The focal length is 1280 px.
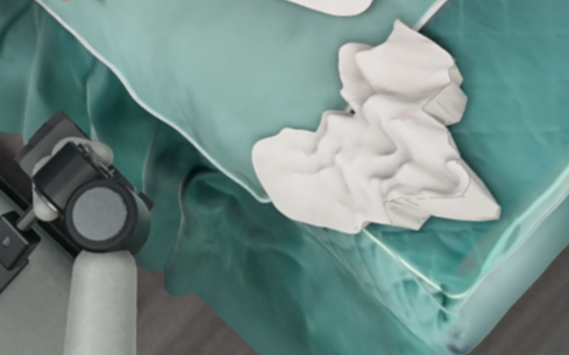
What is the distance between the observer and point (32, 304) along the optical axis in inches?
68.73

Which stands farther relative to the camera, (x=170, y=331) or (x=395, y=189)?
(x=170, y=331)

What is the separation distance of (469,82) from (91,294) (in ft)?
1.520

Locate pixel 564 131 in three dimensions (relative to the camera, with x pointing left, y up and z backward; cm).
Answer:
(-27.9, 4.6, -128.3)

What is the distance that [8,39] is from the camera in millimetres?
1554

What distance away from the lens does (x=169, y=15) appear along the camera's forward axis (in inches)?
51.84

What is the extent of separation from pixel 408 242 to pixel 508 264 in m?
0.101

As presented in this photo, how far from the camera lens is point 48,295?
1746mm

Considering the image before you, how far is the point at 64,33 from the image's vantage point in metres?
1.436

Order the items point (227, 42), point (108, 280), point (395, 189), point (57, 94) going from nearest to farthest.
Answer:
point (108, 280) < point (395, 189) < point (227, 42) < point (57, 94)

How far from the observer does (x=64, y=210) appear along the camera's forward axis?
110.0 centimetres

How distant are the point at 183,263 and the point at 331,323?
25.3 centimetres

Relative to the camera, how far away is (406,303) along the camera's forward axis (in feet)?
4.258

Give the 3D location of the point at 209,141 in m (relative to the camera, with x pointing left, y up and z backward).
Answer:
(0.079, 0.038, -1.354)

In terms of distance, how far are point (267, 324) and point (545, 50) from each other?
551 millimetres

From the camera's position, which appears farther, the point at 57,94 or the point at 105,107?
the point at 57,94

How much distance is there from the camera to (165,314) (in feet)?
6.320
